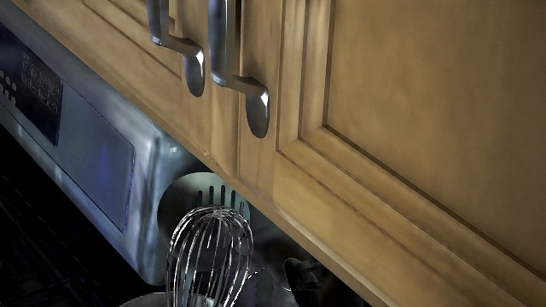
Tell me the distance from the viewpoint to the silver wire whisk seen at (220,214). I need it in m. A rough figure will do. around 0.90 m
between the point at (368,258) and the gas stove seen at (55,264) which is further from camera the gas stove seen at (55,264)
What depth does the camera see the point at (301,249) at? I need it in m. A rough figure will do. around 0.93 m
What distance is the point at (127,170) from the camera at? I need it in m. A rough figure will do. around 1.05 m
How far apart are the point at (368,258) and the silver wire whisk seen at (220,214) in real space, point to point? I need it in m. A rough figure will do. around 0.48 m
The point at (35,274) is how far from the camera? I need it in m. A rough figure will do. around 1.29 m
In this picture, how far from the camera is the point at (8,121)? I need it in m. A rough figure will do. around 1.29 m
